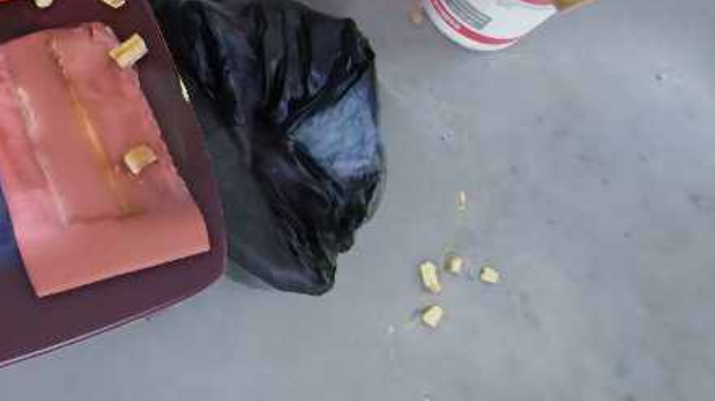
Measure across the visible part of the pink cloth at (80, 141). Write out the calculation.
Real size ≈ 24.8 cm
Endpoints: (44, 29), (123, 272)
Size in pixels = sqrt((123 - 44)^2 + (272 - 29)^2) = 256 px
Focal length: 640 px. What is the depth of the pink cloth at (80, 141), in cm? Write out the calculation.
Depth = focal length * real size / size in pixels = 640 * 24.8 / 256 = 62.0 cm
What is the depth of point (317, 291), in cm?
88.4
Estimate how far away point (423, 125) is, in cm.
122.2
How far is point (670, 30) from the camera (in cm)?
151.1
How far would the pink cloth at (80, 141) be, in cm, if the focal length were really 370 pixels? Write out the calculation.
Depth = focal length * real size / size in pixels = 370 * 24.8 / 256 = 35.8 cm
